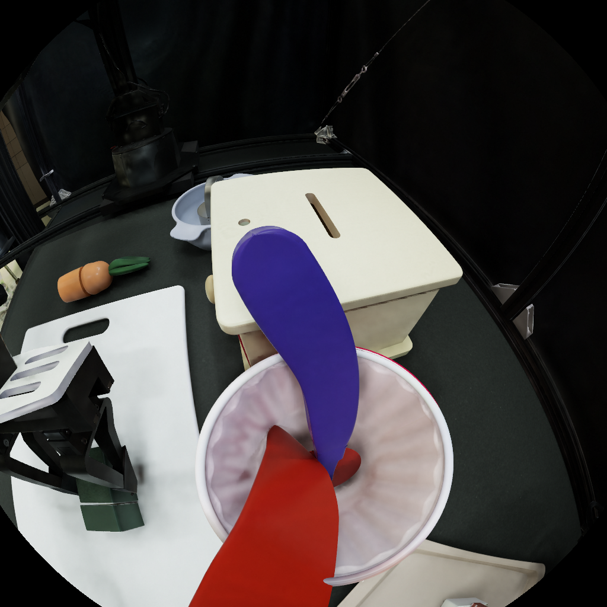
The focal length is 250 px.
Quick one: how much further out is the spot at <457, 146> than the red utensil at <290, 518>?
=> 0.172 m.
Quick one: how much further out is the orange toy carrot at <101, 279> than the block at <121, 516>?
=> 0.138 m.
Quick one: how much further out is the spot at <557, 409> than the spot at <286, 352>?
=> 0.075 m.
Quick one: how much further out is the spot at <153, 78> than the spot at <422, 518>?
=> 0.278 m.
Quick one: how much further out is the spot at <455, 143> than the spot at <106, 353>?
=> 0.046 m.
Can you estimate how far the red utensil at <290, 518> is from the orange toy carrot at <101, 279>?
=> 0.307 m.
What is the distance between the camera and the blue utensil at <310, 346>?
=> 0.085 m.
